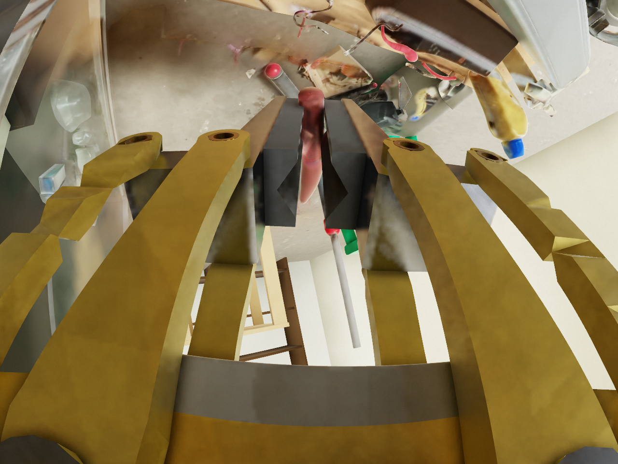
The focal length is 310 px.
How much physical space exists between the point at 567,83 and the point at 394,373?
14.64 inches

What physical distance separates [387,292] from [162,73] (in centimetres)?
93.5

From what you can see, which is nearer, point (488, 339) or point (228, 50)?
point (488, 339)

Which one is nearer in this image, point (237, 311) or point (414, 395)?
point (414, 395)

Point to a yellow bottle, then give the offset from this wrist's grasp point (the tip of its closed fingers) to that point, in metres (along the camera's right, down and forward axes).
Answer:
(500, 102), offset (0.237, -0.116, 0.190)

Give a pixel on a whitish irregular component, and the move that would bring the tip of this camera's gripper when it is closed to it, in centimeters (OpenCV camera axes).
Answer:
[525, 77], offset (25.1, -13.5, 14.7)

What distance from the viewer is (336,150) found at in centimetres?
6.7

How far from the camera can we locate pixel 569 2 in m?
0.10

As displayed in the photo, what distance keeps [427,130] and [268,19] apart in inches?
39.87

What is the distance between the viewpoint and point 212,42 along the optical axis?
27.36 inches

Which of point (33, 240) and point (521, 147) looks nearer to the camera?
point (33, 240)

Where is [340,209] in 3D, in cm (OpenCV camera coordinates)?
(0.8, -0.5, 7.4)

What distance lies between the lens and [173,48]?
0.67 meters

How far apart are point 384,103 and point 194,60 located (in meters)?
0.55

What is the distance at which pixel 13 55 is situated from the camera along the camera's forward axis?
0.548ft

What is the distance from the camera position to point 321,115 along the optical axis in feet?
0.37

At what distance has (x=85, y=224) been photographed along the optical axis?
3.4 cm

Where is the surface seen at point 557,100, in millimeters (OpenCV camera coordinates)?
(1324, -701, 1198)

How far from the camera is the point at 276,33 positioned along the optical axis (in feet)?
2.35
